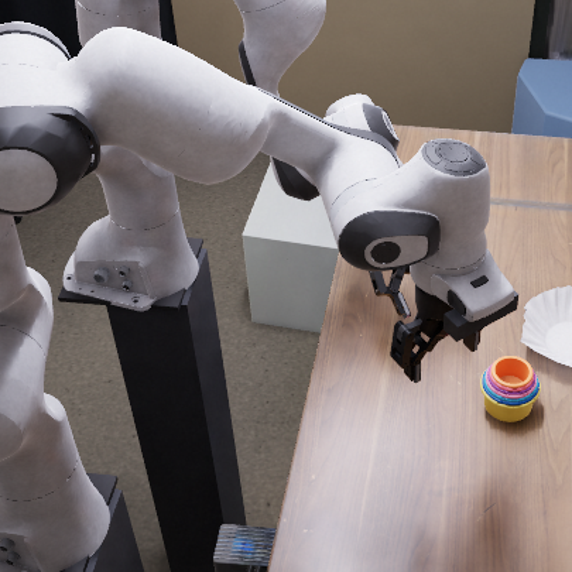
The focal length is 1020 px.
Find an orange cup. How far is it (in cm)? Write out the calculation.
Location: (511, 376)
Edges: (491, 372), (532, 372)
Size in the image = 532 − 491 = 41 px
Physical size ≈ 5.8 cm
Depth = focal length × physical size / size in the image = 1020 × 5.8 / 41 = 144.3 cm
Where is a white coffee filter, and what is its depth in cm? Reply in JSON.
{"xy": [567, 334], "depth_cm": 160.8}
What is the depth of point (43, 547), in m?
1.261
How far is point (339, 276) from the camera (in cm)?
171.6
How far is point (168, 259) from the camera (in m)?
1.646
